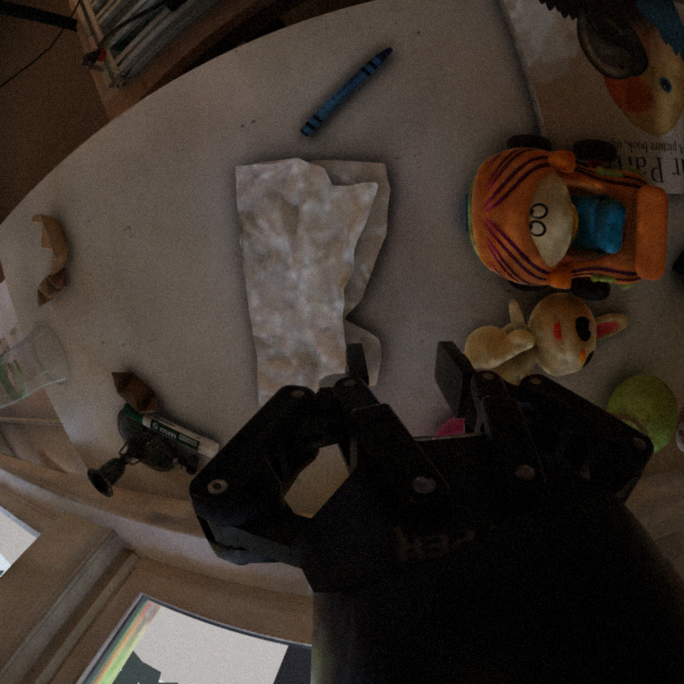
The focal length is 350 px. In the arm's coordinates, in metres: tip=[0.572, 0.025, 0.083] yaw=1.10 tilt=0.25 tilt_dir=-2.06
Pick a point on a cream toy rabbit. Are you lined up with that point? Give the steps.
Cream toy rabbit: at (561, 341)
Going straight down, the gripper lands at: (406, 310)
Error right in the image ≈ 0.100 m
Error up in the image ≈ 0.000 m
Image right, in the arm's axes = (cos(yaw), sin(yaw)) = (cos(1.10), sin(1.10)) = (0.454, 0.891)
Image up, in the arm's axes = (-sin(yaw), cos(yaw)) = (-0.891, 0.454)
Move = error right × image right + error up × image up = 0.100 × (0.454, 0.891) + 0.000 × (-0.891, 0.454) = (0.045, 0.089) m
Goal = tip + move = (0.572, 0.025) + (0.045, 0.089) = (0.617, 0.114) m
Distance to move = √(0.045² + 0.089²) = 0.100 m
Lined up (within 0.02 m)? 0.100 ≥ 0.02, so no
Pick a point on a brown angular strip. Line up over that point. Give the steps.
Brown angular strip: at (47, 285)
Going straight down, the gripper lands at: (406, 310)
Error right in the image ≈ -0.382 m
Error up in the image ≈ 0.028 m
Image right, in the arm's axes = (cos(yaw), sin(yaw)) = (cos(1.10), sin(1.10)) = (0.454, 0.891)
Image up, in the arm's axes = (-sin(yaw), cos(yaw)) = (-0.891, 0.454)
Move = error right × image right + error up × image up = -0.382 × (0.454, 0.891) + 0.028 × (-0.891, 0.454) = (-0.198, -0.328) m
Goal = tip + move = (0.572, 0.025) + (-0.198, -0.328) = (0.374, -0.303) m
Distance to move = √((-0.198)² + (-0.328)²) = 0.383 m
Lined up to begin with (within 0.02 m)? 0.383 ≥ 0.02, so no
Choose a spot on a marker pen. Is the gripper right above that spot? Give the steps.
Marker pen: at (186, 437)
Going straight down, the gripper lands at: (406, 310)
Error right in the image ≈ -0.211 m
Error up in the image ≈ -0.139 m
Image right, in the arm's axes = (cos(yaw), sin(yaw)) = (cos(1.10), sin(1.10)) = (0.454, 0.891)
Image up, in the arm's axes = (-sin(yaw), cos(yaw)) = (-0.891, 0.454)
Move = error right × image right + error up × image up = -0.211 × (0.454, 0.891) + (-0.139) × (-0.891, 0.454) = (0.028, -0.251) m
Goal = tip + move = (0.572, 0.025) + (0.028, -0.251) = (0.600, -0.226) m
Distance to move = √(0.028² + (-0.251)²) = 0.253 m
Lined up (within 0.02 m)? 0.253 ≥ 0.02, so no
